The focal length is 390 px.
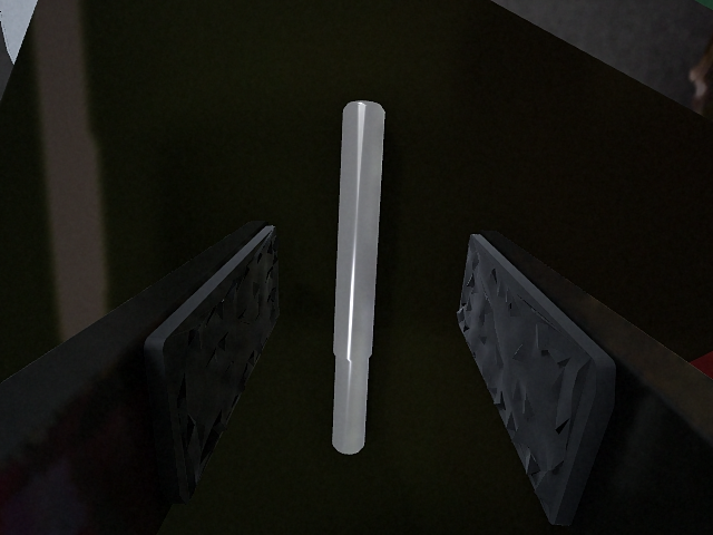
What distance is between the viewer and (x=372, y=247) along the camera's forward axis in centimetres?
9.1

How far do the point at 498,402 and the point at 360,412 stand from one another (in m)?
0.043

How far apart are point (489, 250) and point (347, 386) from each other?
0.047m

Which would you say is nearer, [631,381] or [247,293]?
[631,381]

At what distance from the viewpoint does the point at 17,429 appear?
27 mm

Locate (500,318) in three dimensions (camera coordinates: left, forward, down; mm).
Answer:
(-24, 64, 8)

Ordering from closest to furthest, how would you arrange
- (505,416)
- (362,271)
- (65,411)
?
(65,411) → (505,416) → (362,271)

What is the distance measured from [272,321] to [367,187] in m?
0.036

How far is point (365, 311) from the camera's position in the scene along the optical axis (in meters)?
0.093

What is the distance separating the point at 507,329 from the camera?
6.2cm

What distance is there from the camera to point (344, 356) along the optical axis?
94mm

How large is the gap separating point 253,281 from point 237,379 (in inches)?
0.68

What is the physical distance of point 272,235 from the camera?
0.271 feet

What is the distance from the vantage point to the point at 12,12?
53.7 centimetres

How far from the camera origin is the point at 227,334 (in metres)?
0.057

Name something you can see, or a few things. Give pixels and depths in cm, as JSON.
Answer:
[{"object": "rod", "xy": [357, 151], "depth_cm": 8.7}]

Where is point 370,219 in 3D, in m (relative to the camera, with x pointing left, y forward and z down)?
(-0.003, 0.090, -0.011)

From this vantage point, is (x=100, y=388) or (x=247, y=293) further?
(x=247, y=293)
